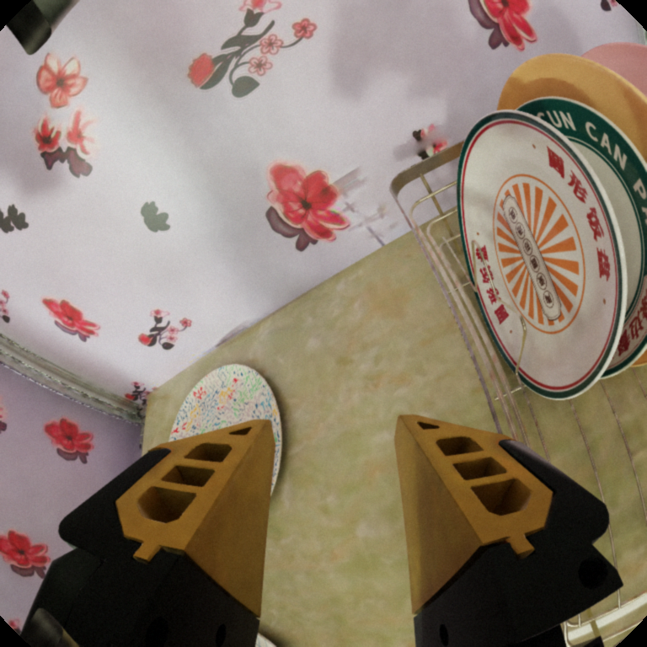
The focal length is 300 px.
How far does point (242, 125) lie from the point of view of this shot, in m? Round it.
That's 0.24 meters.
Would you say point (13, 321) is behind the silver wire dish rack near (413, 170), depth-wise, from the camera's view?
yes
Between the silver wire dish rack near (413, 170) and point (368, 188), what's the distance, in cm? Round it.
approx 8 centimeters
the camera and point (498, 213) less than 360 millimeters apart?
yes
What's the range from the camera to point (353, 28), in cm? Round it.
17 centimeters from the camera.
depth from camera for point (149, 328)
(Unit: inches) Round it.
Maybe 17 inches.
